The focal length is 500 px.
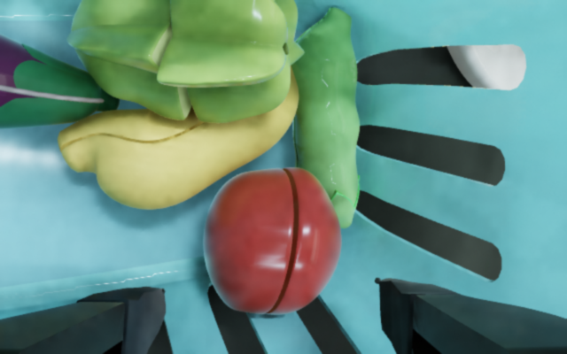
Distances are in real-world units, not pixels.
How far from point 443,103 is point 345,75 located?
0.123 feet

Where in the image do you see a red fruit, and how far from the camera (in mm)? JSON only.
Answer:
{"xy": [263, 233], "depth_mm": 166}

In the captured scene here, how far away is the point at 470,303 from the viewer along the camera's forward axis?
113mm

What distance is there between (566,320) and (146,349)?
0.344 ft

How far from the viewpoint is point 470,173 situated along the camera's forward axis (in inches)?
10.50

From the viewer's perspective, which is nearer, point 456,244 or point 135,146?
point 135,146

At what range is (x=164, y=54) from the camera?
143mm

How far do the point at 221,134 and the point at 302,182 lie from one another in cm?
3.3

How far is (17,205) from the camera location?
184mm

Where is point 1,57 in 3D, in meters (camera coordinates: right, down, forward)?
(-0.084, -0.035, 0.149)

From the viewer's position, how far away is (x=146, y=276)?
0.208 meters

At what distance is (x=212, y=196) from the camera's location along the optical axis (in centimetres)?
21.2

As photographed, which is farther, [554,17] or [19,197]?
[19,197]

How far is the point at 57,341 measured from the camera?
92mm

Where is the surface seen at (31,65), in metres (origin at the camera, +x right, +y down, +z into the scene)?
(-0.078, -0.034, 0.155)

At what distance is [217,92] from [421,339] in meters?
0.094

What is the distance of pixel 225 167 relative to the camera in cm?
17.8

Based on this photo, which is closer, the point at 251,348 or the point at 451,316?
the point at 451,316
